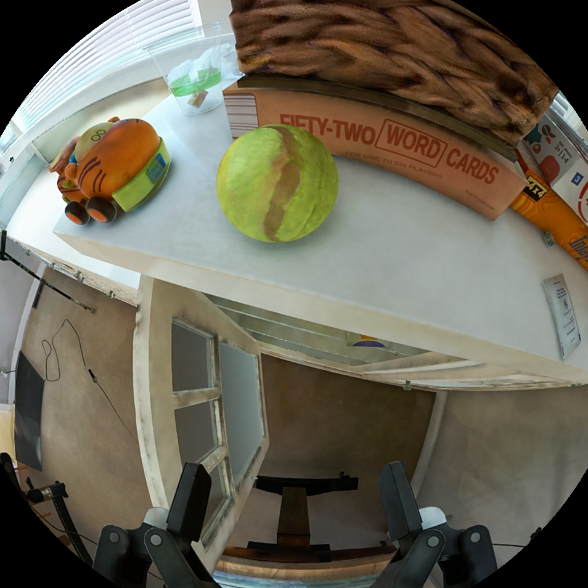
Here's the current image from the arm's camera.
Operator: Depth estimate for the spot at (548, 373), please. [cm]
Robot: 13.9 centimetres.
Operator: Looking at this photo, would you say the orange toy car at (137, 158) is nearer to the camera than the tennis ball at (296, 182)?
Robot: No.
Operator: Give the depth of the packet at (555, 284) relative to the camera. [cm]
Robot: 12.4 centimetres.
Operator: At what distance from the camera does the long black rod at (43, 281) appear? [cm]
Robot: 78.7 centimetres.
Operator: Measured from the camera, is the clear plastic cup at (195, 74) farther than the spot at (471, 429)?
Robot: No.
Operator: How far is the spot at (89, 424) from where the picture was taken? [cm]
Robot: 98.6 centimetres.
